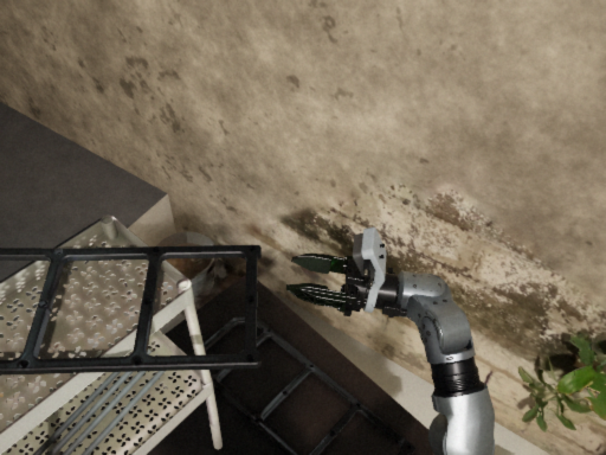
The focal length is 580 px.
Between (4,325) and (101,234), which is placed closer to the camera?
(4,325)

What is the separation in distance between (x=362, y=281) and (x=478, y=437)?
0.229 m

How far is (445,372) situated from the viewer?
0.708 m

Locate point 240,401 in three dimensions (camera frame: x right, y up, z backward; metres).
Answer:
(-0.125, -0.350, -1.179)

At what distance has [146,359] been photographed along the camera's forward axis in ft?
2.127

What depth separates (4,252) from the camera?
74.5 cm

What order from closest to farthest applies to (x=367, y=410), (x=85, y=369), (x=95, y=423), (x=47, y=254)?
(x=85, y=369) < (x=47, y=254) < (x=95, y=423) < (x=367, y=410)

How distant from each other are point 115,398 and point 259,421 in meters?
0.338

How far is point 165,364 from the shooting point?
25.40 inches

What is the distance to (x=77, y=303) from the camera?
29.36 inches

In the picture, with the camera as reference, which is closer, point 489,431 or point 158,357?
point 158,357

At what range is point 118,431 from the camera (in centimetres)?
89.7

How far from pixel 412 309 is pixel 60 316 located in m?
0.446

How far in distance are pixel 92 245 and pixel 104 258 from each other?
0.071 m

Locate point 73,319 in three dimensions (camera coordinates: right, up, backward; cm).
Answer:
(-28.6, -11.5, -73.0)

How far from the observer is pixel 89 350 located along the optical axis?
70.2 cm

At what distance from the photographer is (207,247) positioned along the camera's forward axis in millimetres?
760
